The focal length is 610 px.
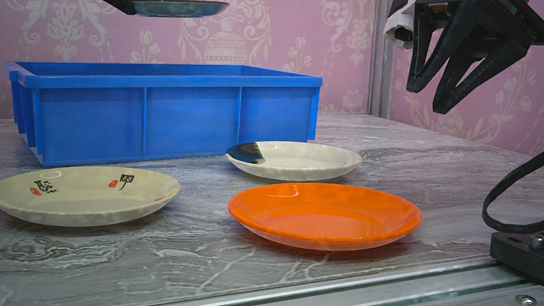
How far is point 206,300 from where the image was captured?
1.152ft

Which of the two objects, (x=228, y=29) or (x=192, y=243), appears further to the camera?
(x=228, y=29)

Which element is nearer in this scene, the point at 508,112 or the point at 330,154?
the point at 330,154

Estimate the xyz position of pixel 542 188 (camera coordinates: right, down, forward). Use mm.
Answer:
(290, 38, 649)

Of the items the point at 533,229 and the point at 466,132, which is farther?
the point at 466,132

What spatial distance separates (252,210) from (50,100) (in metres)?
0.280

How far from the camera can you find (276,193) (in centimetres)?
53.2

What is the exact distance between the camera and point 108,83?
655mm

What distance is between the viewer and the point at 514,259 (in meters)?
0.400

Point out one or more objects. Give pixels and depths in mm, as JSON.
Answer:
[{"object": "blue plastic bin", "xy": [105, 99], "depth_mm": 669}, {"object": "cream plate", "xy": [121, 195], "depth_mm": 539}, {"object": "orange plate", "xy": [358, 227], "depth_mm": 475}]

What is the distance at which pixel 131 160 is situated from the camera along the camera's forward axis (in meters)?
0.698

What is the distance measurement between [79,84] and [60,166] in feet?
0.310

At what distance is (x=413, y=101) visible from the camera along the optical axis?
1.161m

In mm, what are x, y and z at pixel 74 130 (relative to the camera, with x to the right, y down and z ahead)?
(-213, -24, 661)

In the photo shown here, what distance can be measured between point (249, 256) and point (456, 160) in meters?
0.446

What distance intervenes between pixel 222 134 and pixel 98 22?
0.394 meters

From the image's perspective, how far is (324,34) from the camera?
117.6 centimetres

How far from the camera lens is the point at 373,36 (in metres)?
1.218
